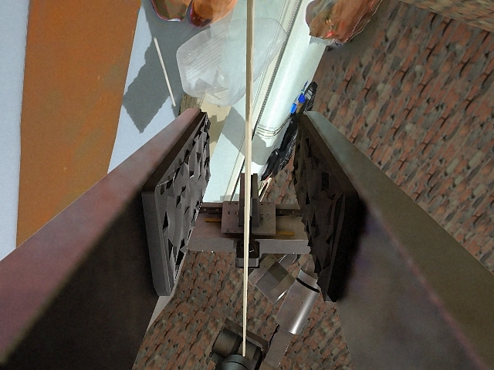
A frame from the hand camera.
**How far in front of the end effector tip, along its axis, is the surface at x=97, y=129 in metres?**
roughly 0.280 m

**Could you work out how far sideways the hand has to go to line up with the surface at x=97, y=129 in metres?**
0.206 m to the left

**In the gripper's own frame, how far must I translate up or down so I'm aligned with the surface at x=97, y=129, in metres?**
0.075 m down

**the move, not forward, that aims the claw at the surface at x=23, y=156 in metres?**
0.236 m to the left, then 0.077 m down

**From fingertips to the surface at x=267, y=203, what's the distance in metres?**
roughly 0.246 m

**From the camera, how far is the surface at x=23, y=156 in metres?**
roughly 0.299 m

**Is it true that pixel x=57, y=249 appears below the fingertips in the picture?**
yes

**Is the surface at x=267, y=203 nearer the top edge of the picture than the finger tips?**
no

